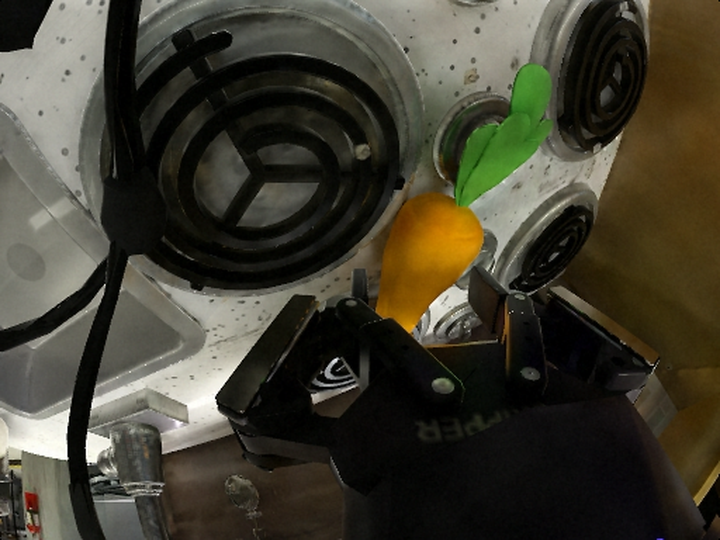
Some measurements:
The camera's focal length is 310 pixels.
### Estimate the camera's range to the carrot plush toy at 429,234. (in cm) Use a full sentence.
The distance between the lens and the carrot plush toy at 429,234 is 13.1cm.

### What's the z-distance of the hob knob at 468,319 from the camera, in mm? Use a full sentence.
Along the camera's viewing axis, the hob knob at 468,319 is 272mm out.

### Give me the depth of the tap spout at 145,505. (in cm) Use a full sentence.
The range from the camera to the tap spout at 145,505 is 14.1cm.

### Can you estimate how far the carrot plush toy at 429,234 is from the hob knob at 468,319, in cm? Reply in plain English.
Straight-line distance, the hob knob at 468,319 to the carrot plush toy at 429,234: 16.9cm.

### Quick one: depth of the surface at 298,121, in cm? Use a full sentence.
The estimated depth of the surface at 298,121 from the camera is 9.6cm.

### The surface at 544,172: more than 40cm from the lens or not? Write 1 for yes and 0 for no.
0

